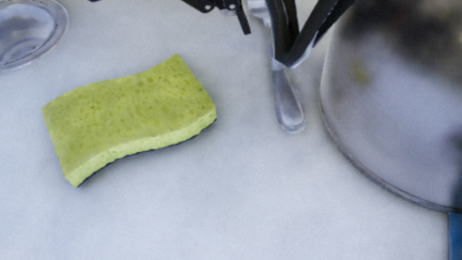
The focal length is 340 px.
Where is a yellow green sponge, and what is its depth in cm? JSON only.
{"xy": [106, 126], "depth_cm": 25.6}
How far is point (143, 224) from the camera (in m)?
0.233
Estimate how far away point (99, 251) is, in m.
0.223
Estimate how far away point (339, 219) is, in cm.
23.6
